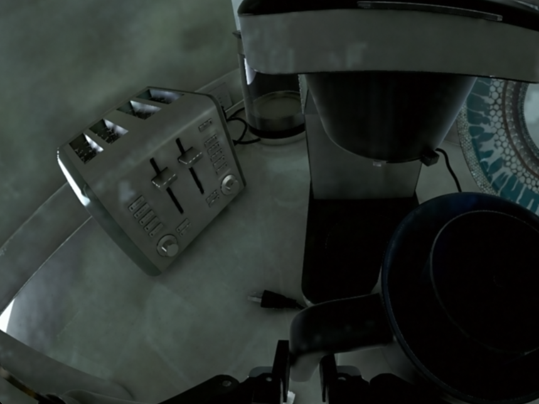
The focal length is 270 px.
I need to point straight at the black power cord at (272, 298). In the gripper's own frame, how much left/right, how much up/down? Move 1.6 inches left and 1.4 inches down.
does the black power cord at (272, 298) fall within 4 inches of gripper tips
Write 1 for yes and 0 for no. 0
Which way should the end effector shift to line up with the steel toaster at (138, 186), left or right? I'm going with left.
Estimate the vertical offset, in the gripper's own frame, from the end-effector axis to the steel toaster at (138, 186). Go 4.1 inches up.
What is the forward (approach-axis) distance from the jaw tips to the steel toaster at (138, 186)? 5.9 inches.
